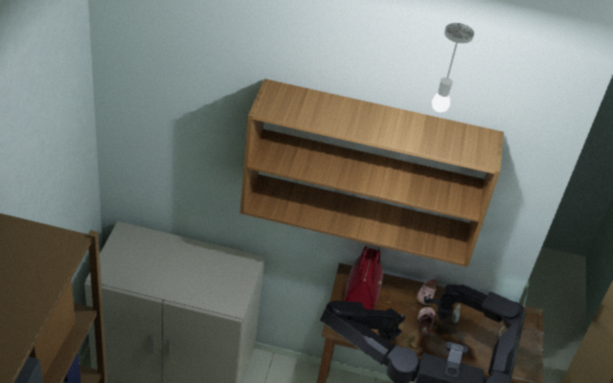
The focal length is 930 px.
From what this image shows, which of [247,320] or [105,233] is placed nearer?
[247,320]

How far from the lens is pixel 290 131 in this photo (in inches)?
166.43

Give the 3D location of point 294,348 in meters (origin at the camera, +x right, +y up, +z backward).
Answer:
(-0.068, -0.889, -5.264)

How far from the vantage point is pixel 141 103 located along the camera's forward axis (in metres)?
4.312

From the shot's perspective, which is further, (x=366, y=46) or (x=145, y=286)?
(x=145, y=286)

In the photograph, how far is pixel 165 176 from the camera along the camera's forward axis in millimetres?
4590

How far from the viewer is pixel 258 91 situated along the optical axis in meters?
4.116

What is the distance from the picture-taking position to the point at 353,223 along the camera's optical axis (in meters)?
4.266

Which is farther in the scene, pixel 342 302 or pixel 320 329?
pixel 320 329

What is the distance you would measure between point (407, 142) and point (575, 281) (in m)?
2.641

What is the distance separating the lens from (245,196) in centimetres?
419.8

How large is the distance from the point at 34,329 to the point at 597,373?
3158mm

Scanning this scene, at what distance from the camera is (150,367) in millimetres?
4862

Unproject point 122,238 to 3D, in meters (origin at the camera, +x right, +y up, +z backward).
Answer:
(-0.945, -0.243, -4.754)

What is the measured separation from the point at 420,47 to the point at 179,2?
3.372 feet

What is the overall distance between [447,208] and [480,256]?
0.590m

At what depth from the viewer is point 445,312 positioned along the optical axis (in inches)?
166.43
